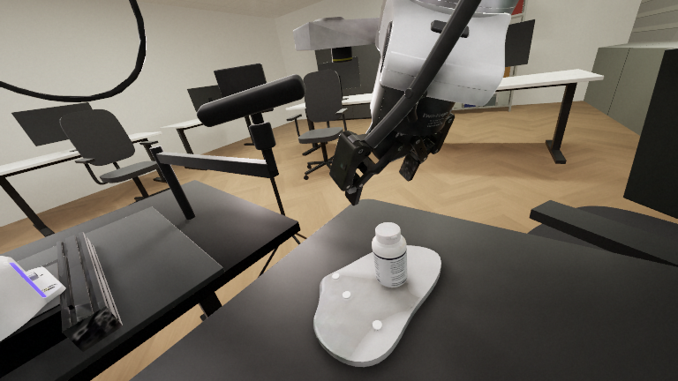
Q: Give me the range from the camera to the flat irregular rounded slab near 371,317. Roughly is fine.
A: In this image, the depth of the flat irregular rounded slab near 371,317 is roughly 0.35 m.
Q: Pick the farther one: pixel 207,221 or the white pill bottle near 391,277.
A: Checking pixel 207,221 against the white pill bottle near 391,277, the farther from the camera turns out to be pixel 207,221.
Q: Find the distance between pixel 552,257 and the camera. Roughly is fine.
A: Pixel 552,257 appears at a camera distance of 0.41 m.
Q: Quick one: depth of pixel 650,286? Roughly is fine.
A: Pixel 650,286 has a depth from the camera of 0.34 m.
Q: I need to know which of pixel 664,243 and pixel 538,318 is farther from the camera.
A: Between pixel 664,243 and pixel 538,318, the greater distance from the camera belongs to pixel 664,243.
